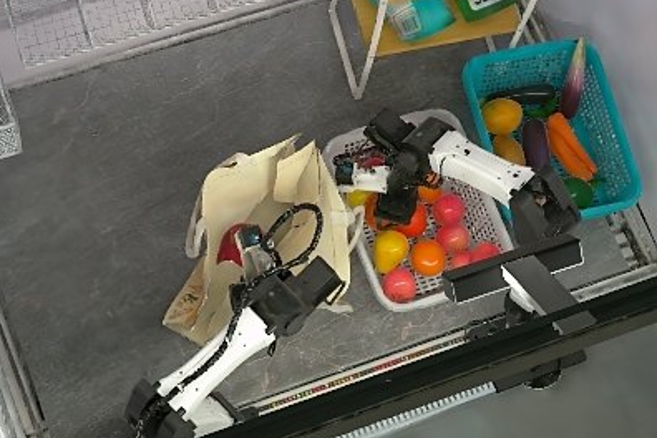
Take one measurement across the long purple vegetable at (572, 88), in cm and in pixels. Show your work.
Real span ~ 16.0 cm
Endpoints: (566, 119), (583, 34)
Span in the image = sqrt((583 - 566)**2 + (119 - 34)**2) = 87 px
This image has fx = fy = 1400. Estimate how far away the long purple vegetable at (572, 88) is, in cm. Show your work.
Distance = focal length * real span / span in the image = 1400 * 16.0 / 87 = 257.5 cm
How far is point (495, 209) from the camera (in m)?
2.518
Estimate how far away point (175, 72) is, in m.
2.662
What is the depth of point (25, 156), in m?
2.579
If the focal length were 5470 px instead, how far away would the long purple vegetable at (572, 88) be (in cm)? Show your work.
Distance = focal length * real span / span in the image = 5470 * 16.0 / 87 = 1006.0 cm
